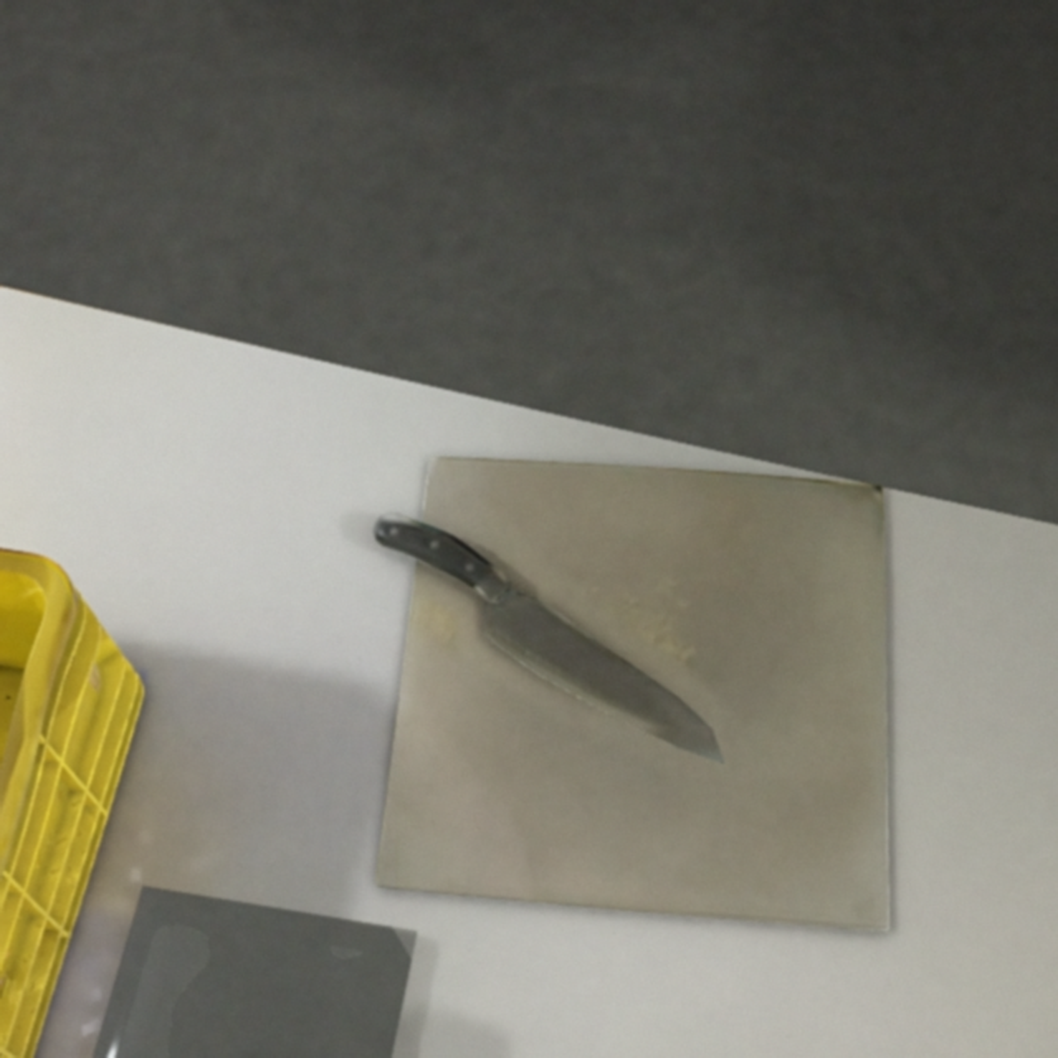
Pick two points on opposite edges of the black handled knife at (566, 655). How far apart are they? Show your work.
True size ≈ 32.0 cm
Edge pixels: (377, 519), (711, 760)
Apparent size = √((711 - 377)² + (760 - 519)²) = 412 px
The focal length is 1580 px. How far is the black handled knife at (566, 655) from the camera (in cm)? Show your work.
Depth = focal length × true size / apparent size = 1580 × 32.0 / 412 = 122.7 cm
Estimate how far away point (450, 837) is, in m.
1.146
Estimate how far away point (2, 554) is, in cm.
106.0
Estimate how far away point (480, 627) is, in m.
1.228
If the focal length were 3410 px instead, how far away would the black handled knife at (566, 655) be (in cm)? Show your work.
Depth = focal length × true size / apparent size = 3410 × 32.0 / 412 = 264.9 cm
